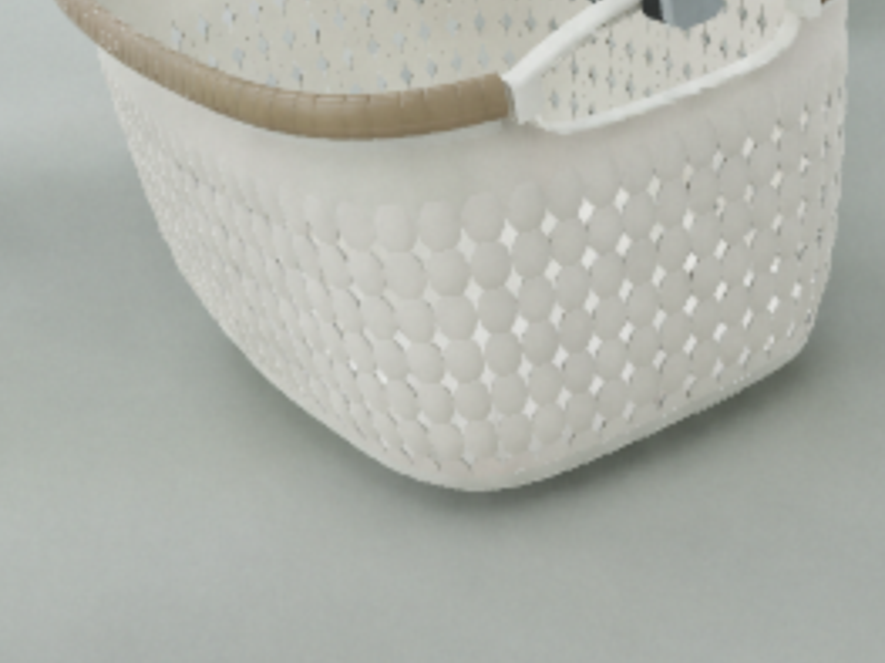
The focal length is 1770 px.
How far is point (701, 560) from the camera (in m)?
0.557
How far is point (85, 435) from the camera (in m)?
0.689
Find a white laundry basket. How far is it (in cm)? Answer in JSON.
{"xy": [432, 264], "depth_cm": 53.2}
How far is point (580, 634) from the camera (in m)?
0.536
